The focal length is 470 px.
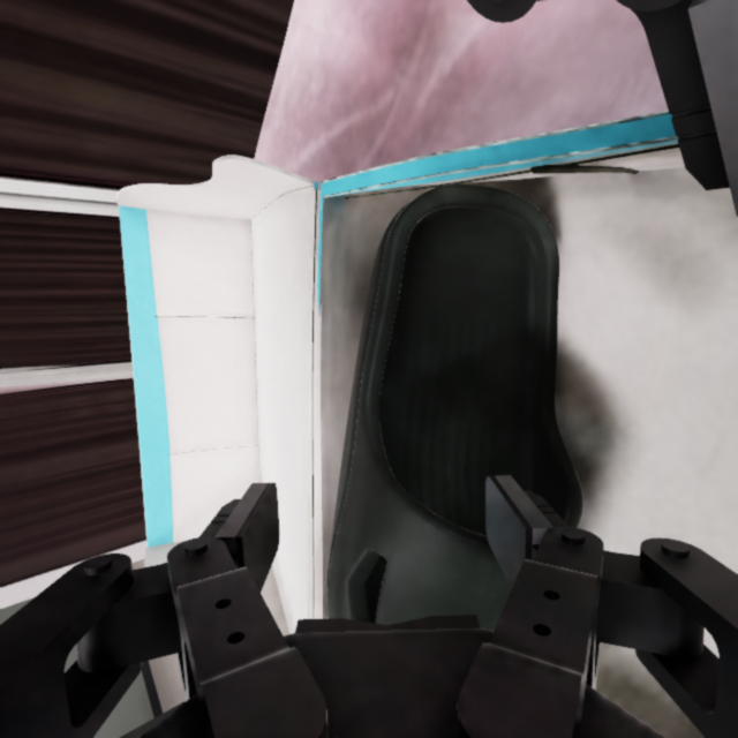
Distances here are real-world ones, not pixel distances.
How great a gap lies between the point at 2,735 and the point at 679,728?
0.26m

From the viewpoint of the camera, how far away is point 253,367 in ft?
1.33

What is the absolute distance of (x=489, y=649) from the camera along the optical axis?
0.198ft

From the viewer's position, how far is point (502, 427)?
23.5cm

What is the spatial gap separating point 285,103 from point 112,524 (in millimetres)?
1032

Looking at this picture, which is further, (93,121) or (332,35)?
(93,121)

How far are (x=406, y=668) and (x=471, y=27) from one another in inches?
11.46

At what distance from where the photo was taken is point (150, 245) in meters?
0.36

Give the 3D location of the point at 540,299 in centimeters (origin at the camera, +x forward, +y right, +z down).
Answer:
(22.6, 8.3, -3.4)

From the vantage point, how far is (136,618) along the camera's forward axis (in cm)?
9.4

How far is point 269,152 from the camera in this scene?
0.42 metres

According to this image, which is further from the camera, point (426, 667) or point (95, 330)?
point (95, 330)

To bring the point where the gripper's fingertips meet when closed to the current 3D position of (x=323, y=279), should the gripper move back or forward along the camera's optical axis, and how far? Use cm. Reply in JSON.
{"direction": "forward", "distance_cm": 6.5}

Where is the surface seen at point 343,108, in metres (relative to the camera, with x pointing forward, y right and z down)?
(0.338, -0.019, -0.188)

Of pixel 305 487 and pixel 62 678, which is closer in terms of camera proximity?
pixel 62 678

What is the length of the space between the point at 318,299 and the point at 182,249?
206 millimetres

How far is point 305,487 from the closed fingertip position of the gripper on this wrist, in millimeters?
106

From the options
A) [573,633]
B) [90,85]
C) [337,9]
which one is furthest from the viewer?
[90,85]

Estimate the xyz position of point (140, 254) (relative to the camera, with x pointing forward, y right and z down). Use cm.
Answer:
(35.7, -17.5, -8.8)

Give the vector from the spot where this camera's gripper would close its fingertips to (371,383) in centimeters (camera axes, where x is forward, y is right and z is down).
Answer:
(6.1, -0.3, -3.8)

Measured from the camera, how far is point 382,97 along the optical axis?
30.6 centimetres

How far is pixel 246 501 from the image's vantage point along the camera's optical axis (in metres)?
0.13

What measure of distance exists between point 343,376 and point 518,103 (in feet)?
0.53

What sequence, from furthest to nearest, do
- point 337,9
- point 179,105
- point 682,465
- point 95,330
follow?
point 95,330, point 179,105, point 337,9, point 682,465

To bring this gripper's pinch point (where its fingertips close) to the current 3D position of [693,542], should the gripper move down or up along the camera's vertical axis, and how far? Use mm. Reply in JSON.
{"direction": "down", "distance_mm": 27}

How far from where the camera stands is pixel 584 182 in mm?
206

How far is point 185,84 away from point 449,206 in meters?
0.55
